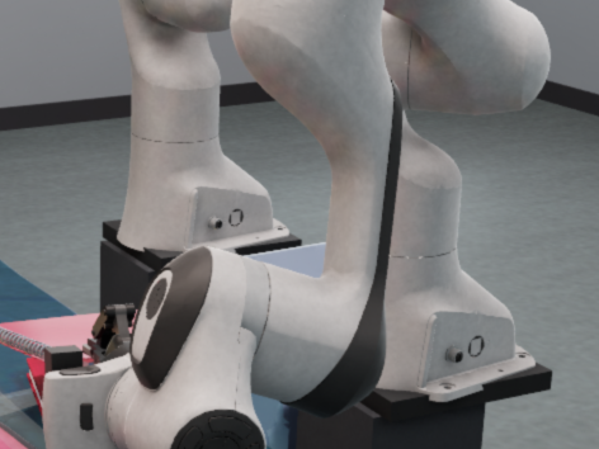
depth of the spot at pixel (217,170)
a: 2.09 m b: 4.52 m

a

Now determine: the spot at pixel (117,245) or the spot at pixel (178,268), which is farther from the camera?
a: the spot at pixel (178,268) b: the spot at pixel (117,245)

b

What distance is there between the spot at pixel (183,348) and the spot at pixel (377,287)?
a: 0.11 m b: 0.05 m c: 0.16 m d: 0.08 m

c

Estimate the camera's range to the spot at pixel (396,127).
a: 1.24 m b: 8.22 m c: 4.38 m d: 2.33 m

a

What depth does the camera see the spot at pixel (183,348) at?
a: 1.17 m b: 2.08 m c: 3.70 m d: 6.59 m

a

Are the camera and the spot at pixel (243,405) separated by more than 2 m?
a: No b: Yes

a

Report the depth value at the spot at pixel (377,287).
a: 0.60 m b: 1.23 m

b

